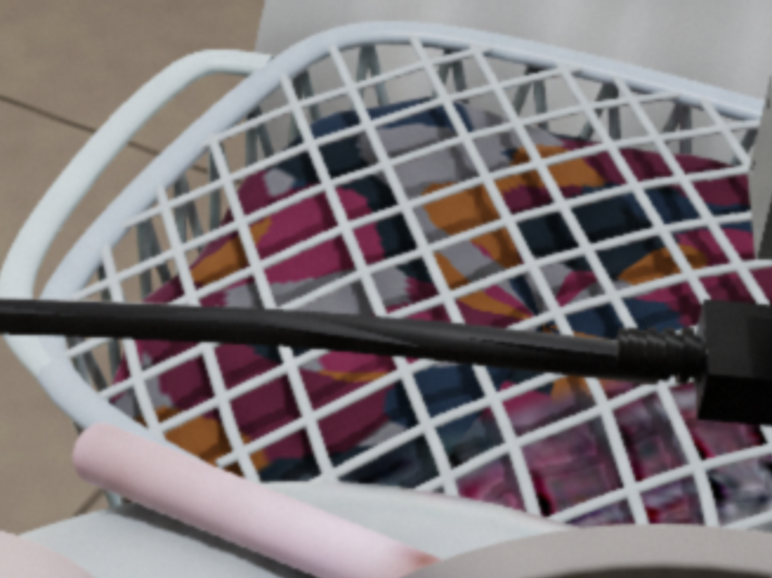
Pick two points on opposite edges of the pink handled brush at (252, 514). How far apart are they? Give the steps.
Actual size ≈ 2.0 cm
Opposite edges: (240, 544), (264, 486)
Size in the image = sqrt((264 - 240)^2 + (544 - 486)^2) = 63 px
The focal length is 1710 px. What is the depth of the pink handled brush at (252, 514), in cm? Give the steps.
Depth = focal length * actual size / size in the image = 1710 * 2.0 / 63 = 54.3 cm
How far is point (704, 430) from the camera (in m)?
0.708
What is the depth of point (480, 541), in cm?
54.2
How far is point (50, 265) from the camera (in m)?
1.292
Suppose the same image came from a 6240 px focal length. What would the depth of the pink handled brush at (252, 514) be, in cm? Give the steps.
Depth = focal length * actual size / size in the image = 6240 * 2.0 / 63 = 198.1 cm
